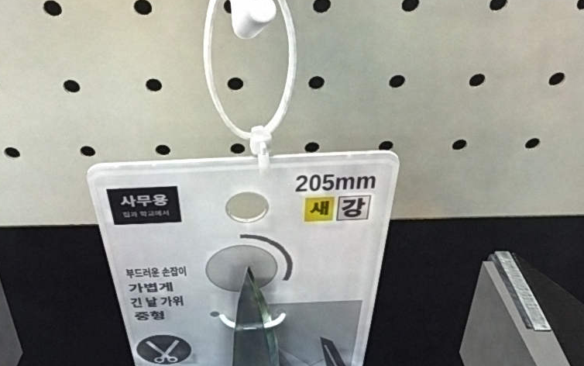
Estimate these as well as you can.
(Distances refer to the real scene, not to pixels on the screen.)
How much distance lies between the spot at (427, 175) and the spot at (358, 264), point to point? ~3.5 inches
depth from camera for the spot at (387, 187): ~5.4 inches
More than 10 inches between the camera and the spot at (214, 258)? no
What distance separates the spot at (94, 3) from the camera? ~6.9 inches
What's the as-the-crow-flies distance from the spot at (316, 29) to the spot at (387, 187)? ~2.8 inches
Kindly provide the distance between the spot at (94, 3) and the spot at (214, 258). ~3.6 inches
